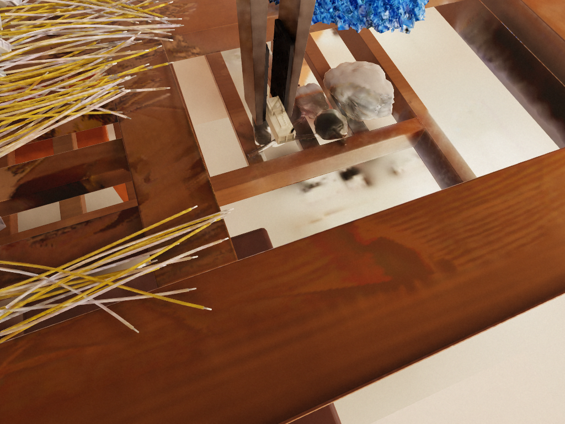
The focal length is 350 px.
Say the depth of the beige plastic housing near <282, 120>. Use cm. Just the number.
20.3
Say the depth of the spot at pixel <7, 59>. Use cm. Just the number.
25.5
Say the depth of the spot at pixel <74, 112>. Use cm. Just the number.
22.9
